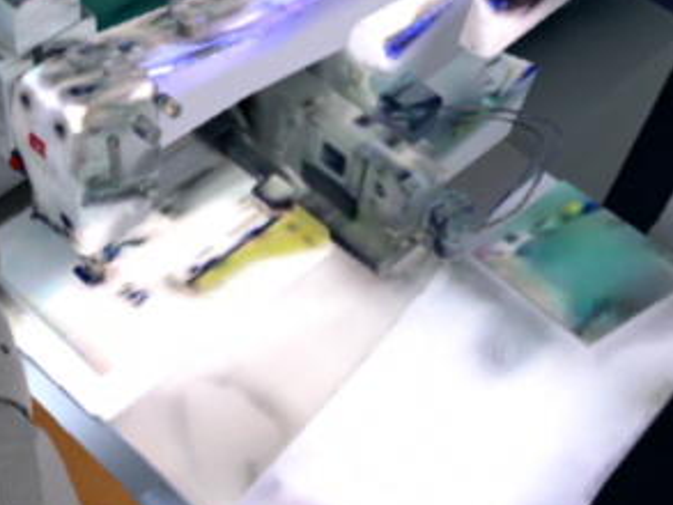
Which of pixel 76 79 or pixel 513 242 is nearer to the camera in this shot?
pixel 76 79

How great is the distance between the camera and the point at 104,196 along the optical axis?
109.3 centimetres

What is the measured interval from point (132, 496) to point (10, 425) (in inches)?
12.75

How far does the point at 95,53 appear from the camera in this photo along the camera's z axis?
3.514 feet

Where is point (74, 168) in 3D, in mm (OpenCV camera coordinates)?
(-258, -83, 1038)

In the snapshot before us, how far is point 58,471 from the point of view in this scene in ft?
2.595

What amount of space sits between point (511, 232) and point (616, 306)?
0.538 feet

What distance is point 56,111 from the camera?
1026mm

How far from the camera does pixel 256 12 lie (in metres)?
1.165

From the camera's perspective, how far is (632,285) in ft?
4.546

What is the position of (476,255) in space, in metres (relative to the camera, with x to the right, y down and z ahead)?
(0.179, 0.005, 1.381)

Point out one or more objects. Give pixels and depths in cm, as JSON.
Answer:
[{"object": "sewing machine", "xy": [295, 28], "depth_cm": 119.0}, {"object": "small teal mat", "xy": [582, 249], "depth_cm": 141.4}]

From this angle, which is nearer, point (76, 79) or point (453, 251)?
point (76, 79)

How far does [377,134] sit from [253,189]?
17.6 centimetres

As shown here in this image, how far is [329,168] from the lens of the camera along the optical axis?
132.1cm

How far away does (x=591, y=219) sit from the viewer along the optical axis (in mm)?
1452

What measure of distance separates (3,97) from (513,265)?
2.180ft
